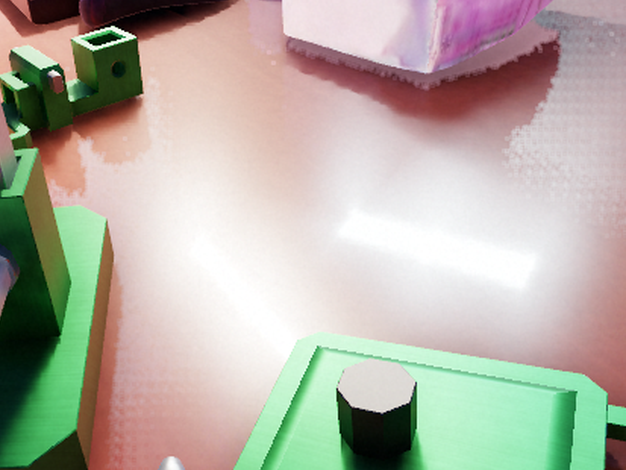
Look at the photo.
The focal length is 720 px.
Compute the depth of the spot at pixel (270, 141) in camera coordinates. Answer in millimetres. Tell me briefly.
Looking through the camera, the spot at pixel (270, 141) is about 309 millimetres away.
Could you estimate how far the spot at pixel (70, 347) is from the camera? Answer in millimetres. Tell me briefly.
The spot at pixel (70, 347) is at a depth of 180 millimetres.
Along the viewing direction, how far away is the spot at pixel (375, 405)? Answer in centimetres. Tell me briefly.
The depth of the spot at pixel (375, 405) is 15.7 centimetres.
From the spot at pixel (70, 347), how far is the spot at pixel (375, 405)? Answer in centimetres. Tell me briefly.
From the spot at pixel (70, 347) to the spot at pixel (375, 405) it is 8.0 centimetres.
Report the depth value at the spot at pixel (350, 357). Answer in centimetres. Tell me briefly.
The distance between the lens and the spot at pixel (350, 357) is 19.2 centimetres.
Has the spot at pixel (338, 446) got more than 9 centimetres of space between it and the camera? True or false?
True.
